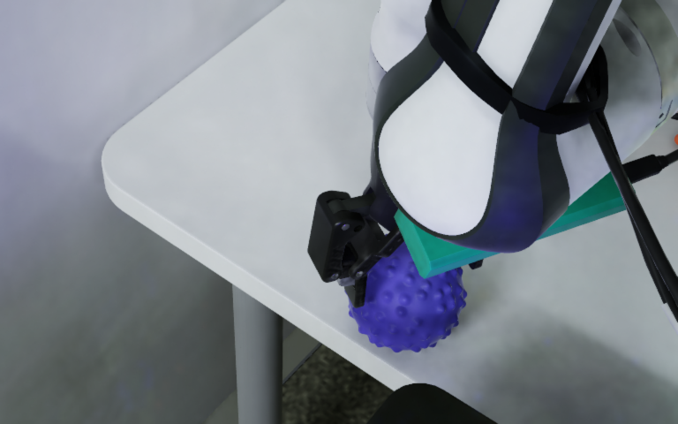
From the camera's viewpoint, the farther of the spot at pixel (205, 319) and the spot at pixel (628, 166) is the spot at pixel (205, 319).
Seen from the camera, the spot at pixel (168, 314) lies further off than the spot at pixel (576, 89) by about seven hundred seventy-seven millimetres.
In camera coordinates, the spot at pixel (576, 337) has a depth of eight hundred seventy-three millimetres.
The distance from the camera to the spot at pixel (217, 142) comes out to nine hundred eighty-seven millimetres.
From the lens, the spot at pixel (68, 64) is about eight hundred ninety-seven millimetres away.
The vector from the spot at pixel (205, 319) to the spot at pixel (576, 337) has a length of five hundred seventy millimetres.
